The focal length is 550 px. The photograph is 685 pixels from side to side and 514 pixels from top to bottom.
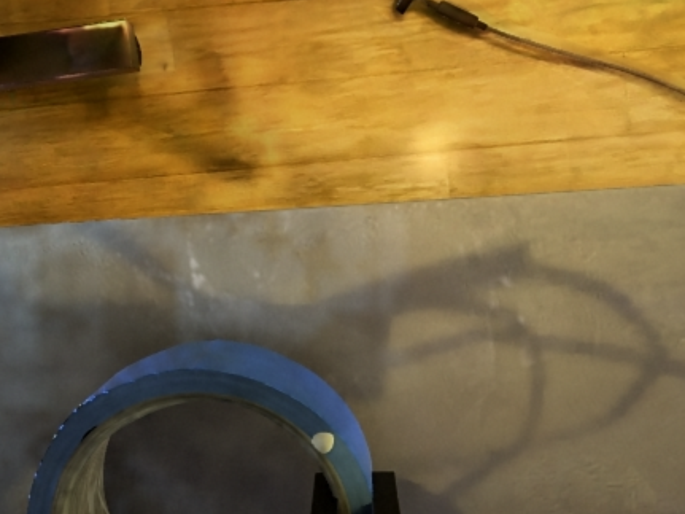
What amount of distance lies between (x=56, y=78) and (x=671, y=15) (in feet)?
3.22

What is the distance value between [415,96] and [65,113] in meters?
0.59

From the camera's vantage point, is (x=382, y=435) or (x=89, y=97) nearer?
(x=382, y=435)

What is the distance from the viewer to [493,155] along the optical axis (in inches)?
36.41

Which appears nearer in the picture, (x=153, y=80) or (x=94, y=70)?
(x=94, y=70)

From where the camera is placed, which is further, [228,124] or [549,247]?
[228,124]

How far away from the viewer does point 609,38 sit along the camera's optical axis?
0.90 m

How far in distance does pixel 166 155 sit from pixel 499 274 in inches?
33.43

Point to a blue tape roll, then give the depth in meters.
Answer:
[72,492], 0.153 meters

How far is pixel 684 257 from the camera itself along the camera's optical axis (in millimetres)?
186

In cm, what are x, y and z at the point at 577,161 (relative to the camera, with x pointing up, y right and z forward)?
(16.1, 39.7, 92.2)

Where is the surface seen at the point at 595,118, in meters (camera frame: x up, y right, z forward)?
(0.232, 0.424, 0.915)

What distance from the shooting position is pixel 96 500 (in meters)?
0.17

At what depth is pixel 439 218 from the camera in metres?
0.19

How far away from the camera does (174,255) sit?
19.1cm

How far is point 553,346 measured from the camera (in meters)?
0.19

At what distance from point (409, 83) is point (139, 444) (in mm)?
824

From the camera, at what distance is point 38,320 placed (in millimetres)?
194
